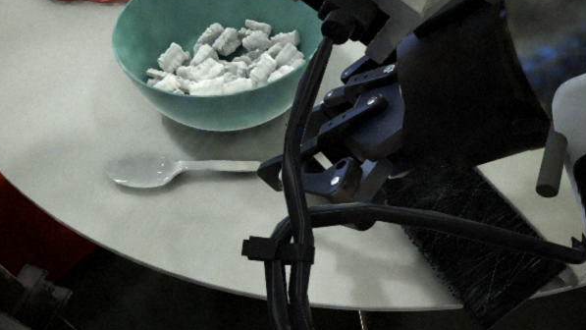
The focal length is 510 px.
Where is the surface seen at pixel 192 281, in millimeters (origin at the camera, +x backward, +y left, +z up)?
(-339, 67, -78)

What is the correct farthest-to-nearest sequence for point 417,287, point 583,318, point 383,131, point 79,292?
point 79,292
point 583,318
point 417,287
point 383,131

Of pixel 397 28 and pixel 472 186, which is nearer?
pixel 397 28

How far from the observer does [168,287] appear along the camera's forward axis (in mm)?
1139

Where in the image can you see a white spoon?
[164,169]

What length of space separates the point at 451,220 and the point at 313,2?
2.75 inches

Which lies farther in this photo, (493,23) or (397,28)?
(493,23)

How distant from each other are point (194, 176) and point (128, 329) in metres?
0.824

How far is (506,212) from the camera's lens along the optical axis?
0.325m

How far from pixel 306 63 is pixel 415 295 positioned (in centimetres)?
17.4

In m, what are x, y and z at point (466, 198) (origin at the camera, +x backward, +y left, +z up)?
(-0.338, -0.117, -0.023)

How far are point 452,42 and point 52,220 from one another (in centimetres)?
94.6

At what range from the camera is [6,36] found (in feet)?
1.665

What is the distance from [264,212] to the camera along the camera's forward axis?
365 millimetres

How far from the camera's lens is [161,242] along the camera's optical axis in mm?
355

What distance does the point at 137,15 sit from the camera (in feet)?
1.393

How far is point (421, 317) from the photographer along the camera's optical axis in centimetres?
106.5

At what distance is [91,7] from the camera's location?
531 millimetres
